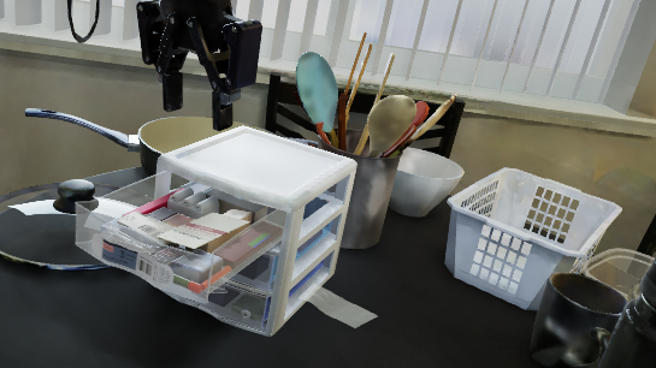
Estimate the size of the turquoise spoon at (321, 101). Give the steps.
Actual size ≈ 12.1 cm
Edges: (305, 52), (331, 129)
Apparent size = √((331 - 305)² + (129 - 52)²) = 81 px
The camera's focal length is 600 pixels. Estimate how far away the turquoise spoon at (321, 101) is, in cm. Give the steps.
Depth = focal length · actual size / apparent size = 600 · 12.1 / 81 = 89.6 cm
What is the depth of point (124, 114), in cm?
149.2
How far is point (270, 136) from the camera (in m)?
0.823
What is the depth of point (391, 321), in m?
0.756
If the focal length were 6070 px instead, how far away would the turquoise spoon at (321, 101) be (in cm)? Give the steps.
Depth = focal length · actual size / apparent size = 6070 · 12.1 / 81 = 906.8 cm
